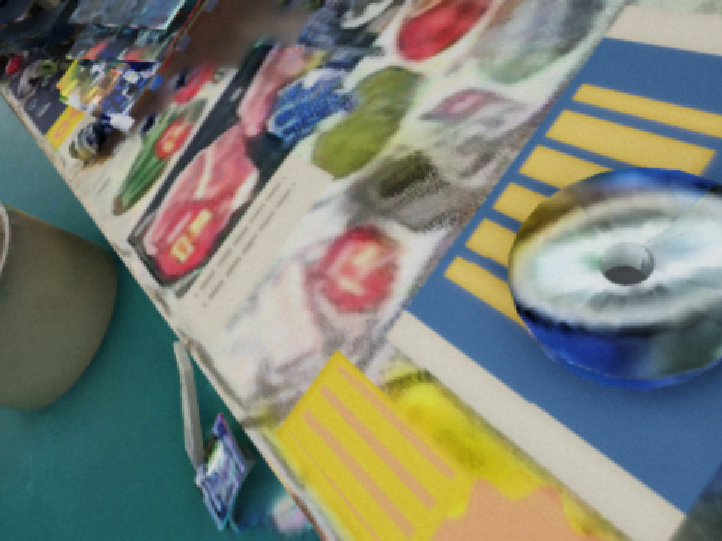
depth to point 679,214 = 68 mm
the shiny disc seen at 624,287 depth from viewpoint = 68 mm
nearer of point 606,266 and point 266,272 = point 606,266
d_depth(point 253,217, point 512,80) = 31 mm
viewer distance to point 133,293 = 203 mm
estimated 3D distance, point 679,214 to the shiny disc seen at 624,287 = 15 mm
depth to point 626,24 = 103 mm
